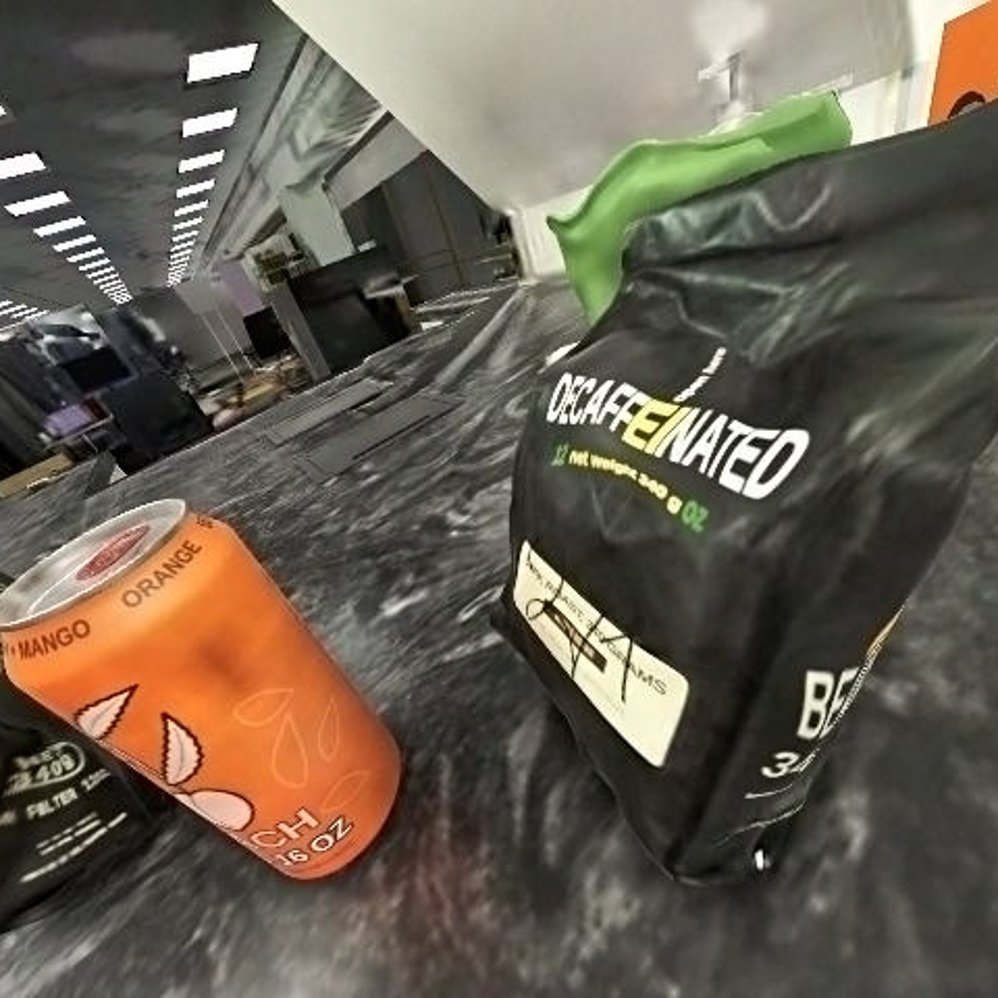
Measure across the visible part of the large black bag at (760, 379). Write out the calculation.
Actual span ≈ 12.9 cm
Edges: (613, 299), (970, 493)
Apparent span = √((970 - 613)² + (493 - 299)²) = 406 px
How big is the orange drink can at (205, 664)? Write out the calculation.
Actual span ≈ 15.6 cm
Edges: (49, 555), (394, 797)
Apparent span = √((394 - 49)² + (797 - 555)²) = 421 px
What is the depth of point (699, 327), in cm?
15.2
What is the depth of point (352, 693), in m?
0.187
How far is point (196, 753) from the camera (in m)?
0.133
